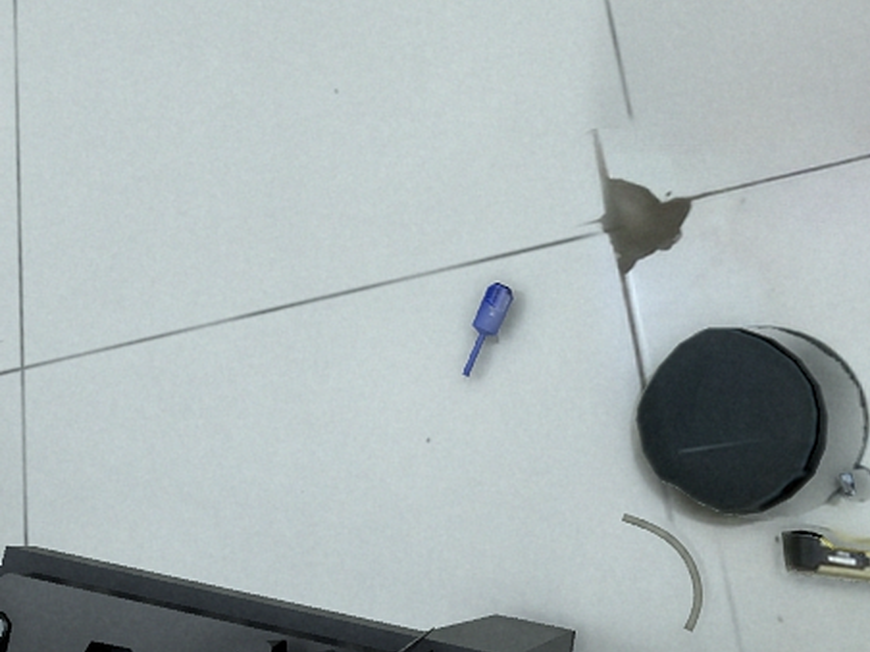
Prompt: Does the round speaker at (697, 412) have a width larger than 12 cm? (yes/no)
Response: no

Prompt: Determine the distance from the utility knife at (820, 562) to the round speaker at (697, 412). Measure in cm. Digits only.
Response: 9.8

